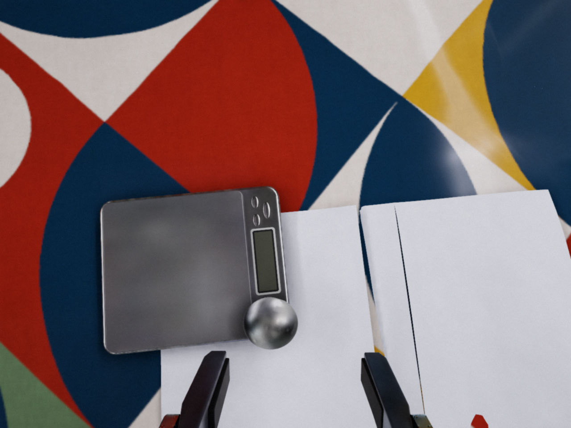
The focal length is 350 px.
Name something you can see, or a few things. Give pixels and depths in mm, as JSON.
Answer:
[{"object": "silver pocket scale", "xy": [221, 263], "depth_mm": 241}, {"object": "shiny grey ball", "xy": [266, 317], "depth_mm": 211}]

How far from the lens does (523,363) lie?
24.8cm

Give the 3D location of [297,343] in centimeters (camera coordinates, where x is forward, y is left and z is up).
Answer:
(25.0, -0.8, -9.2)

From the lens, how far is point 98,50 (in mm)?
281

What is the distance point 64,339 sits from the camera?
250 mm

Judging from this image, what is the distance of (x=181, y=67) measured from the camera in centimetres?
28.1

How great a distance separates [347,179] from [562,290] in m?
0.171

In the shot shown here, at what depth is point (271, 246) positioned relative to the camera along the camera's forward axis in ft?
0.811

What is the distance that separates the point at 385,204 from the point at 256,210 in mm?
97

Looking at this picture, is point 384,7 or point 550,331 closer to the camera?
point 550,331

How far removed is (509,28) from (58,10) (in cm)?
37.0

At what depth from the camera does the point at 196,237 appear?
244 mm

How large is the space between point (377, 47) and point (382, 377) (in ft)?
0.812

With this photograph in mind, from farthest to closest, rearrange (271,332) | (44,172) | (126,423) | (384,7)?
(384,7)
(44,172)
(126,423)
(271,332)

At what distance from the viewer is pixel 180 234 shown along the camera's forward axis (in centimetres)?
24.4

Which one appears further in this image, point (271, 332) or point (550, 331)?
point (550, 331)

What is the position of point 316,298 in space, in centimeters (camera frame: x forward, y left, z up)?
(25.3, -2.2, -6.0)

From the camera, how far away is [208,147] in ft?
0.894
